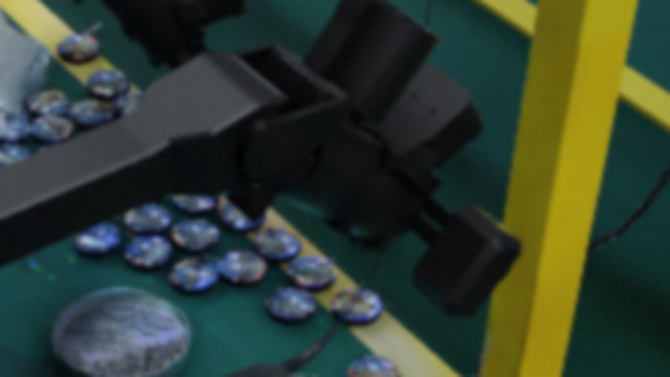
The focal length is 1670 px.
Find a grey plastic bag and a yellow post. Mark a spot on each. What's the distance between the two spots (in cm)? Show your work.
Grey plastic bag: pixel (12, 77), depth ~ 175.1 cm
Yellow post: pixel (527, 318), depth ~ 124.7 cm
Gap across the image ~ 51.8 cm
Depth gap = 175.1 - 124.7 = 50.4 cm
Straight-line distance = sqrt(gap across the image**2 + depth gap**2) = sqrt(51.8**2 + 50.4**2) = 72.3 cm
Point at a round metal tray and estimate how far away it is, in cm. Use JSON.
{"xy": [107, 310], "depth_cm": 148.5}
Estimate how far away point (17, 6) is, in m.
1.89
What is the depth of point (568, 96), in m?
1.11
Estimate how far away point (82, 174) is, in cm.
89.0
